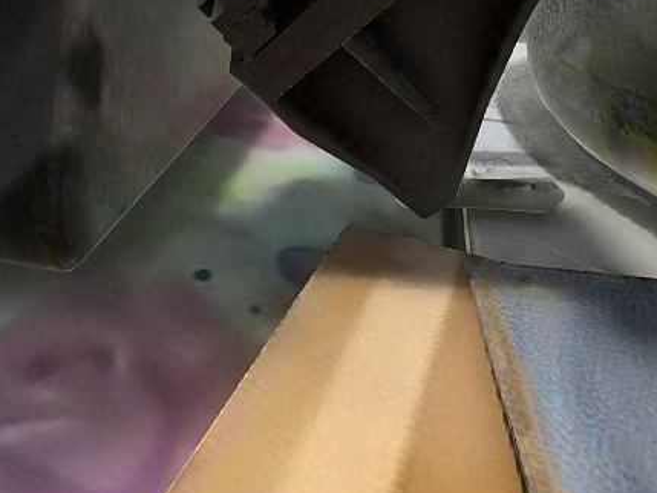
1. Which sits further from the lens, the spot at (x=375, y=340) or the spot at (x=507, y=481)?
Probably the spot at (x=375, y=340).
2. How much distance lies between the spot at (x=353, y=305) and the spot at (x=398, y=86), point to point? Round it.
I get 2 inches.
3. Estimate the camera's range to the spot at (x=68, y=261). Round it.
Its depth is about 5 inches.
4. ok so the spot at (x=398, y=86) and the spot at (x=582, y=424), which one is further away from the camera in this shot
It would be the spot at (x=398, y=86).
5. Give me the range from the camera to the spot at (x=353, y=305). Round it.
That's 5 inches.
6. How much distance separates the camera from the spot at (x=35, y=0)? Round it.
I'd estimate 5 inches.
